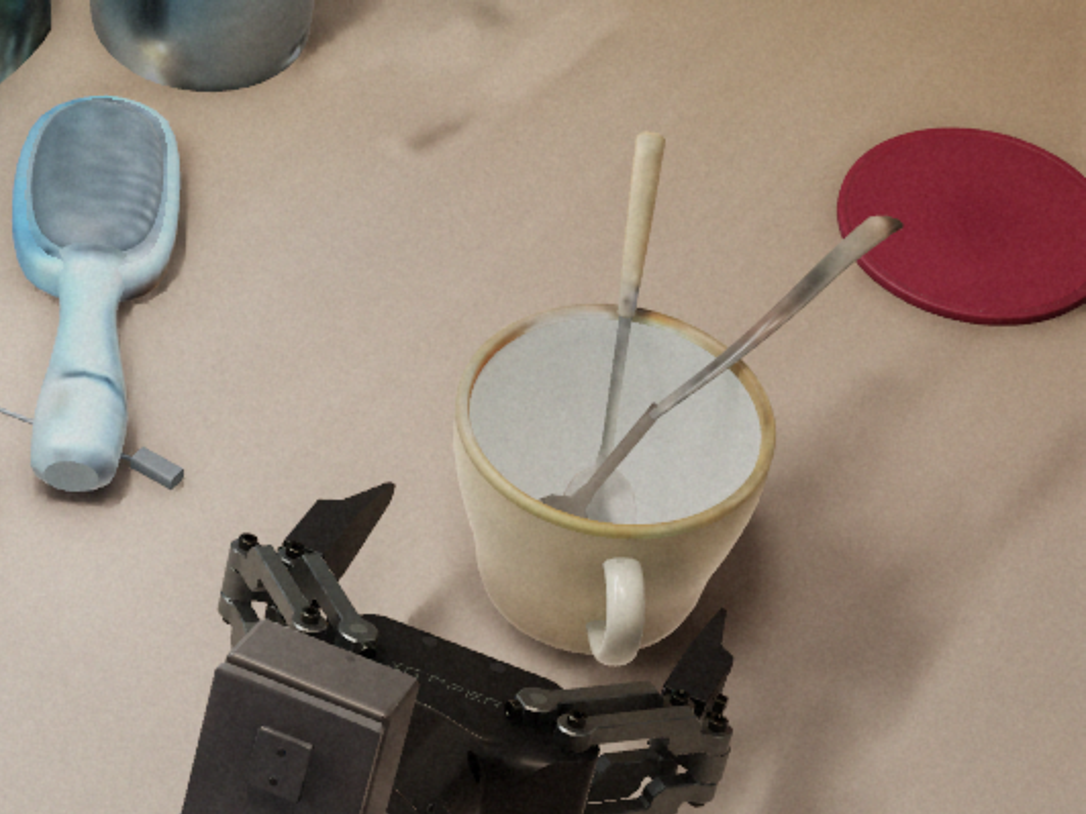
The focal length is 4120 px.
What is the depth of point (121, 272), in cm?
128.5
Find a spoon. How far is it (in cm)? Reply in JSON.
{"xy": [819, 280], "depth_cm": 120.3}
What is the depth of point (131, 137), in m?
1.316
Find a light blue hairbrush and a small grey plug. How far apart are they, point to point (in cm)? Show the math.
Light blue hairbrush: pixel (121, 174), depth: about 130.3 cm
Small grey plug: pixel (166, 476), depth: about 123.7 cm
Difference in the image plane: about 9.6 cm
Depth difference = 130.3 - 123.7 = 6.6 cm
Total distance = sqrt(difference in the image plane^2 + depth difference^2) = sqrt(9.6^2 + 6.6^2) = 11.6 cm
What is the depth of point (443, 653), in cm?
110.9
